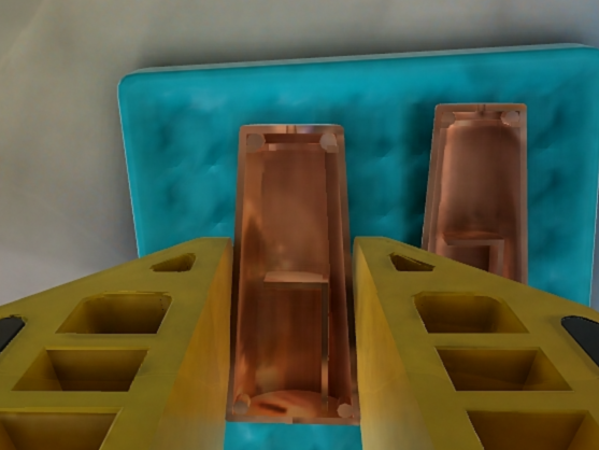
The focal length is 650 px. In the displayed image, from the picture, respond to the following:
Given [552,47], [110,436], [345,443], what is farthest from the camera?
[345,443]

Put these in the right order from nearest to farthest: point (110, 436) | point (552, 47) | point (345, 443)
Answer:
point (110, 436)
point (552, 47)
point (345, 443)

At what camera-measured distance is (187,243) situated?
9.5cm

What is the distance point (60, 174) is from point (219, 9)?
4.8 centimetres

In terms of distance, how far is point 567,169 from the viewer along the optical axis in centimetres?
12.4

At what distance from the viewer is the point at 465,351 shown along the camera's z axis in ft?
0.225

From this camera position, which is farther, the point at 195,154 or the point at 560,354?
the point at 195,154

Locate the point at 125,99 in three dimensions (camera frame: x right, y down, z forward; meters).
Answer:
(-0.033, -0.023, 0.121)

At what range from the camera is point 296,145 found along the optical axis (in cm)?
10.1

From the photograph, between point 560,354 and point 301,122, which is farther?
point 301,122

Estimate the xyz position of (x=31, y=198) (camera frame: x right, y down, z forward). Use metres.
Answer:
(-0.057, -0.006, 0.137)

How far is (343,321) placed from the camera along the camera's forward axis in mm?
104

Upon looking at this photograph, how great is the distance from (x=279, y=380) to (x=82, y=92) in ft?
0.229

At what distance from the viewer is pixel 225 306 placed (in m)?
0.096

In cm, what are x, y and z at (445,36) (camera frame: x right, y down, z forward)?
(2.8, -3.7, 12.5)

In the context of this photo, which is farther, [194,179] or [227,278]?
[194,179]

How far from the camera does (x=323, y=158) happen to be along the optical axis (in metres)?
0.101

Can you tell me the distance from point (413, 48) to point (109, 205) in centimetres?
7.0

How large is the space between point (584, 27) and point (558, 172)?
2.8 centimetres

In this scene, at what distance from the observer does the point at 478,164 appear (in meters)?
0.121

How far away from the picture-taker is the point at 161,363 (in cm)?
6.5

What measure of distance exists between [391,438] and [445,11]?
85 millimetres

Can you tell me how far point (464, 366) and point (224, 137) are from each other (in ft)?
0.238
